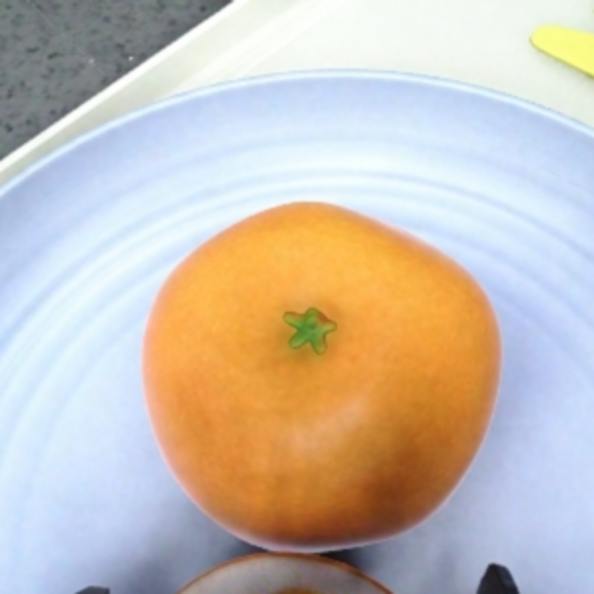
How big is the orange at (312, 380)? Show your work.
Actual size ≈ 6.6 cm
Edge pixels: (145, 324), (486, 438)
Apparent size = √((486 - 145)² + (438 - 324)²) = 360 px
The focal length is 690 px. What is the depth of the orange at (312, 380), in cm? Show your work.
Distance from the camera = focal length · actual size / apparent size = 690 · 6.6 / 360 = 12.7 cm
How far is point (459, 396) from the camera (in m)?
0.121
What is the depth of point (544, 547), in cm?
15.7
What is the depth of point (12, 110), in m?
0.227
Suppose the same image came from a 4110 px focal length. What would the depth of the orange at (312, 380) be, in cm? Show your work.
Distance from the camera = focal length · actual size / apparent size = 4110 · 6.6 / 360 = 75.3 cm
